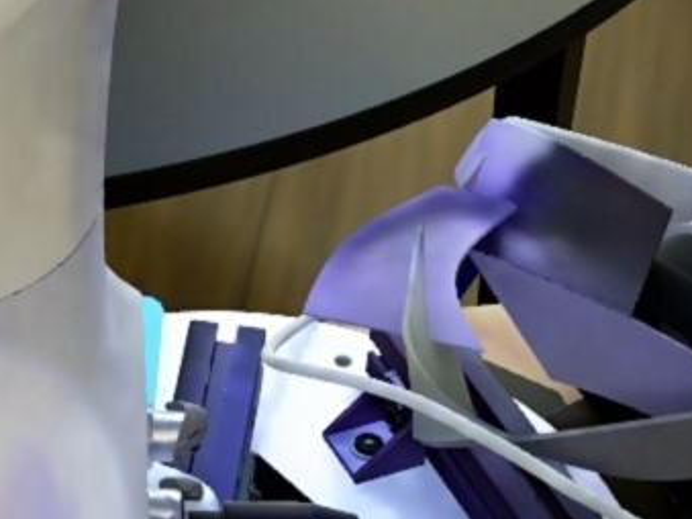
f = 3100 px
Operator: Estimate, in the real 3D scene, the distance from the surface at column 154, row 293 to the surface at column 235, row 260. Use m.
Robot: 0.07 m.
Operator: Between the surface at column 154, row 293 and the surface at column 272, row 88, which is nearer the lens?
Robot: The surface at column 272, row 88.
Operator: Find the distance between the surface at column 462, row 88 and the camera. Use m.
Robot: 1.27 m.
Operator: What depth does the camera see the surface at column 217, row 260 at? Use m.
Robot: 2.33 m.
